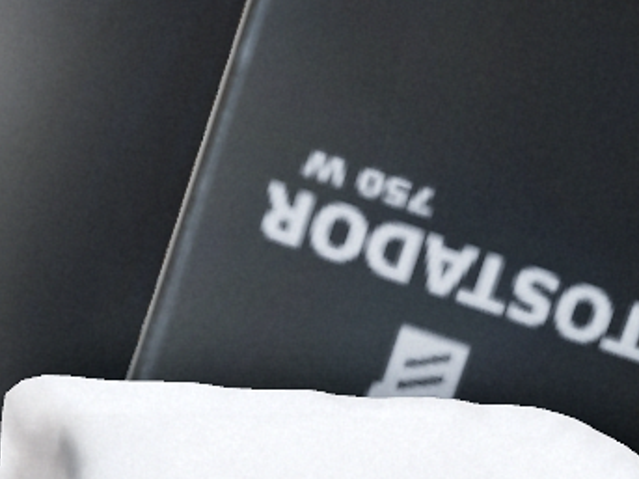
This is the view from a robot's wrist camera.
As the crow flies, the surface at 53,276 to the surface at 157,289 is 1.2 centimetres.
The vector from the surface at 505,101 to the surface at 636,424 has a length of 3.9 centimetres.
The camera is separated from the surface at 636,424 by 14.2 centimetres.
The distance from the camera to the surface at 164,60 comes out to 14.0 centimetres.
